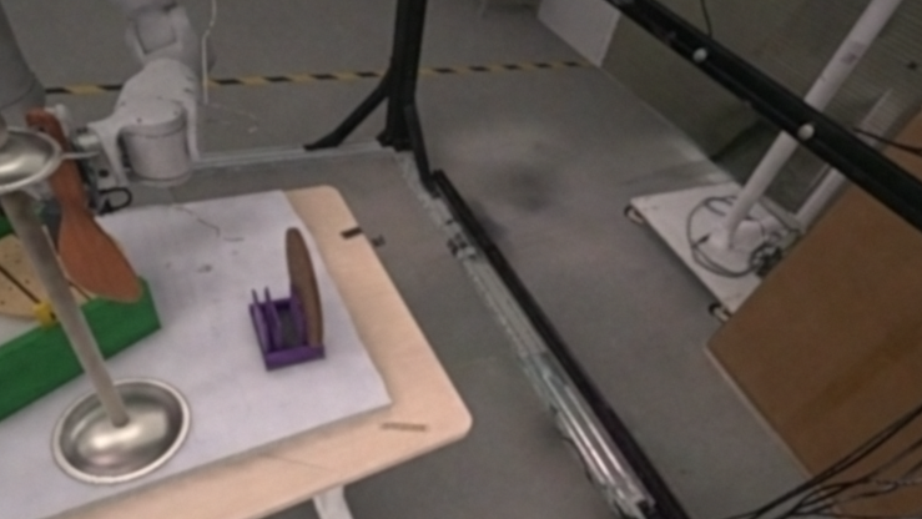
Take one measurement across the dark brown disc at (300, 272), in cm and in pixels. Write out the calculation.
Actual span ≈ 16.5 cm
Edge pixels: (289, 227), (319, 346)
Span in pixels = sqrt((319 - 289)^2 + (346 - 227)^2) = 123 px
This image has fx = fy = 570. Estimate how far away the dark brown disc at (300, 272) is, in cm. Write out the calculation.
Distance = focal length * actual span / span in pixels = 570 * 16.5 / 123 = 76.5 cm
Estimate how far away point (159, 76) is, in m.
0.83
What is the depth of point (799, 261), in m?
1.64
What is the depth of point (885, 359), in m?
1.46
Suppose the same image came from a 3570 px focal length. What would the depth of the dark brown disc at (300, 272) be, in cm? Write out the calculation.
Distance = focal length * actual span / span in pixels = 3570 * 16.5 / 123 = 478.9 cm
